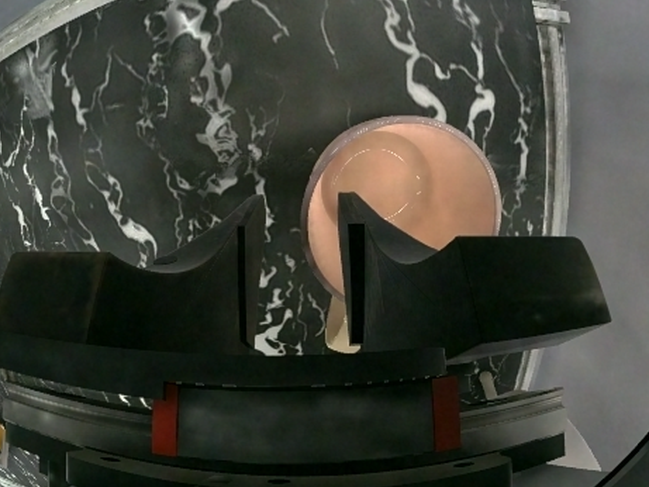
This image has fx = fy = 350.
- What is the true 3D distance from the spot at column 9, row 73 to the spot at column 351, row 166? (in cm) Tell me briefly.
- Approximately 29.5cm.
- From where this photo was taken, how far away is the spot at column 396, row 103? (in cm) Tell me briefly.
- The depth is 20.9cm.
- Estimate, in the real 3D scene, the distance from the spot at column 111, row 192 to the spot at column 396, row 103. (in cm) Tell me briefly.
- roughly 21.1cm
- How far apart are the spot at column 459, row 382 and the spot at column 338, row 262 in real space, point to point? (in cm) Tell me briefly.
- Approximately 11.3cm.
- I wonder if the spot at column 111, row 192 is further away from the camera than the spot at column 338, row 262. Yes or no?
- yes
